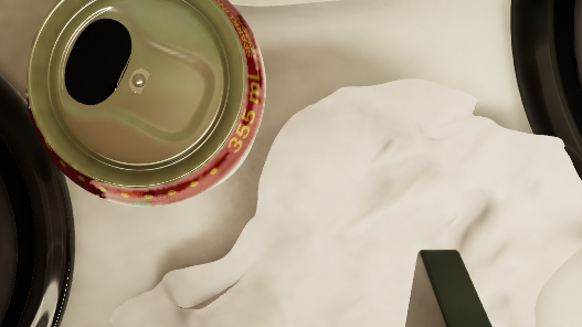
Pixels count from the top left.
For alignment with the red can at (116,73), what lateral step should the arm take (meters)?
left by 0.039
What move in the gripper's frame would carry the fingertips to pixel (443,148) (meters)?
right by 0.087, down by 0.036 and forward by 0.119
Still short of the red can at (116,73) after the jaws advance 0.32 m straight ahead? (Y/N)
N.
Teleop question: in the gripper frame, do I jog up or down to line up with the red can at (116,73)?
down
